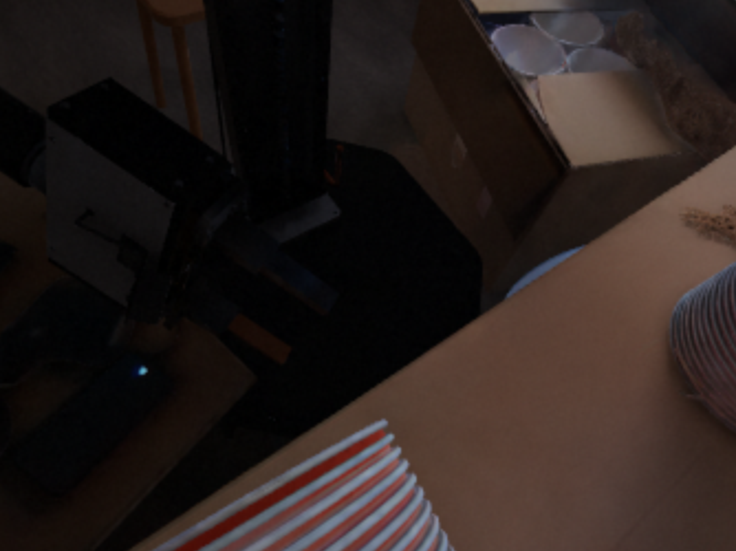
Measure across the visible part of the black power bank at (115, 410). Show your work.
True span: about 7.4 cm
Opposite edges: (90, 385), (138, 433)
Apparent span = sqrt((138 - 90)^2 + (433 - 385)^2) = 68 px
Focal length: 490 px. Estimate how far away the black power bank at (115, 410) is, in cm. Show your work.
Distance from the camera = focal length * true span / apparent span = 490 * 7.4 / 68 = 53.3 cm
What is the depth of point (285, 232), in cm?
84.9
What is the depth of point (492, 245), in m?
1.161
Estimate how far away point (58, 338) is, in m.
0.547
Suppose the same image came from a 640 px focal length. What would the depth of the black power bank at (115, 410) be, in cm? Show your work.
Distance from the camera = focal length * true span / apparent span = 640 * 7.4 / 68 = 69.6 cm
